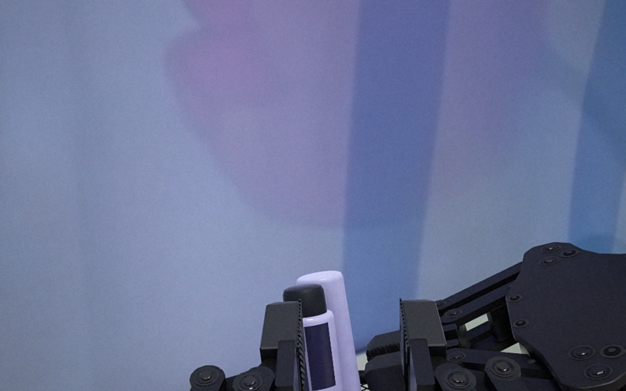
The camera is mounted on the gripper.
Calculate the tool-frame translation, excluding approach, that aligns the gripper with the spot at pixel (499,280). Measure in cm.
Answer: Aligning the claw with the spot at pixel (499,280) in the tool frame takes 5.5 centimeters right and 3.1 centimeters down.
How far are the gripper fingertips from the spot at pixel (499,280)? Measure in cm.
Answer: The distance separating the spot at pixel (499,280) from the fingertips is 8.5 centimeters.
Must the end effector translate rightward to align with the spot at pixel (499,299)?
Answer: yes
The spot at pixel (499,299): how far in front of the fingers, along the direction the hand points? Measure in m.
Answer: For the fingertips to be even with the spot at pixel (499,299), the arm must advance 0.044 meters.
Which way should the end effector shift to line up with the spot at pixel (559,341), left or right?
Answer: In this image, the spot at pixel (559,341) sits on the gripper's right.
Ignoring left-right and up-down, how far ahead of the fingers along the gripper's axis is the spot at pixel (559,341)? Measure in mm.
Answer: In the gripper's forward direction, the gap from the tips to the spot at pixel (559,341) measures 7 millimeters.
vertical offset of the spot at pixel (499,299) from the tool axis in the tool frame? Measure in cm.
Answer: The TCP, moving up or down in gripper coordinates to center on the spot at pixel (499,299), needs to go 2.9 centimeters down.
